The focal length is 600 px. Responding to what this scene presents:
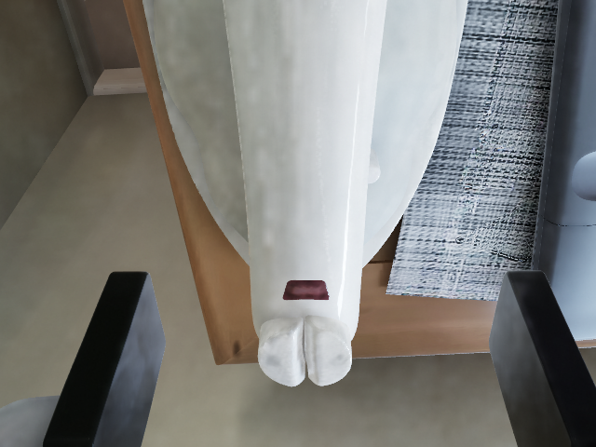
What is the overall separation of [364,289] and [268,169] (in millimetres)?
207

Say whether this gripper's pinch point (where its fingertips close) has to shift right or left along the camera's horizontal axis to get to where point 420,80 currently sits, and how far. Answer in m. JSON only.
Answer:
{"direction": "right", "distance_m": 0.037}

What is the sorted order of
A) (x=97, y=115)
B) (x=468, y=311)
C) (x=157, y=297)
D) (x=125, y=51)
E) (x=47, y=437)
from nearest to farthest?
(x=47, y=437)
(x=468, y=311)
(x=157, y=297)
(x=97, y=115)
(x=125, y=51)

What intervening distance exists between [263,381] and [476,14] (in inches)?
12.43

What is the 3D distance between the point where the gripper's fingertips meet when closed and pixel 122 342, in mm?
43

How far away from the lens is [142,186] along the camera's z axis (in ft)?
2.23

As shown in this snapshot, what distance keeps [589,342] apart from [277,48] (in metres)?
0.32

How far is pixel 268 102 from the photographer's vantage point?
122 mm

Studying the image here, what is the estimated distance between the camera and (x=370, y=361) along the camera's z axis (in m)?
0.46

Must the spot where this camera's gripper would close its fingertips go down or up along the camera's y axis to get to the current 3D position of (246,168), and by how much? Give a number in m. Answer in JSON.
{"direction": "up", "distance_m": 0.025}

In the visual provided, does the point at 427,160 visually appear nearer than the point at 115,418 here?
No

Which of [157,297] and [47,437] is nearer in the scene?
[47,437]

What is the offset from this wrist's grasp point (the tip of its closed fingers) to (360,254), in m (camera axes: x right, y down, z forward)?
(0.010, -0.004, 0.034)

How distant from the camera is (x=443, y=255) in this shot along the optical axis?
0.31 meters

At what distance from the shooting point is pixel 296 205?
136 mm

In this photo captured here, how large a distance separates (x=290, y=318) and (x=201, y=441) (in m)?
0.29

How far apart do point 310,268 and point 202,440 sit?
1.030ft

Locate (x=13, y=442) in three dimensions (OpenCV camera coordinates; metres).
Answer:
(-0.040, 0.031, 0.087)

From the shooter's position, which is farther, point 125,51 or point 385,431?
point 125,51

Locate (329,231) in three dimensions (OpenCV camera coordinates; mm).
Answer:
(7, 2, 141)

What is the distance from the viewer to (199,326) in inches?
19.91

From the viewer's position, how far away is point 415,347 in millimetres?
359

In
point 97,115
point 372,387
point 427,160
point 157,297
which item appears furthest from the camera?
point 97,115

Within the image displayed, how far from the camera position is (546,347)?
3.70 inches

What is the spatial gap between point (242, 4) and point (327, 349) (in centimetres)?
9.4

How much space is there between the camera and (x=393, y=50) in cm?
19.5

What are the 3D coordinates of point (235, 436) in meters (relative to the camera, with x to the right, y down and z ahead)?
(-0.044, 0.149, 0.421)
